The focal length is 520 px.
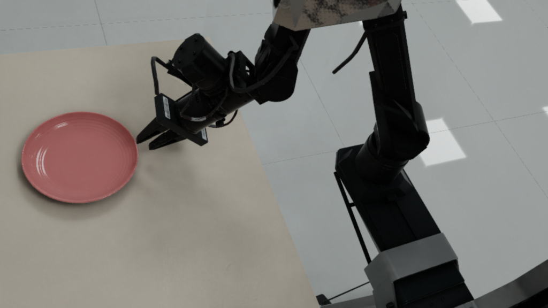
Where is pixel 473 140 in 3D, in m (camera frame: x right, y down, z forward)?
(0.865, -0.057, 2.256)

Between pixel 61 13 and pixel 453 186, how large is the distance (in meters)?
1.73

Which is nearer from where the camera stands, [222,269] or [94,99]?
[222,269]

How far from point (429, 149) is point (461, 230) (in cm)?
37.1

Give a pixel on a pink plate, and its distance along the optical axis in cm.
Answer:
(106, 157), 85.4 cm

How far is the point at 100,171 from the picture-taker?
837mm

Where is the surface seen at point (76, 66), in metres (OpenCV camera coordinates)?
(-0.362, -0.160, 0.951)

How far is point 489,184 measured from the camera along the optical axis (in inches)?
84.07

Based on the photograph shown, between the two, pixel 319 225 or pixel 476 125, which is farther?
pixel 476 125

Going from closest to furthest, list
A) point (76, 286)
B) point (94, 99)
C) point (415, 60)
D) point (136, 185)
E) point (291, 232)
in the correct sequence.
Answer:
point (76, 286) → point (136, 185) → point (94, 99) → point (291, 232) → point (415, 60)

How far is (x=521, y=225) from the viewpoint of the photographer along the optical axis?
6.724 feet

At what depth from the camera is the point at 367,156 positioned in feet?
2.93

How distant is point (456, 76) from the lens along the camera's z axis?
8.135 feet

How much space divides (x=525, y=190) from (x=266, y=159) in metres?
1.10

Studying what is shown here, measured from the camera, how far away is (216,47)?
220.6 centimetres

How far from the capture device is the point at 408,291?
852 millimetres

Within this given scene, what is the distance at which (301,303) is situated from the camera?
79.6 centimetres

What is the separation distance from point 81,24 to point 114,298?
1.64m
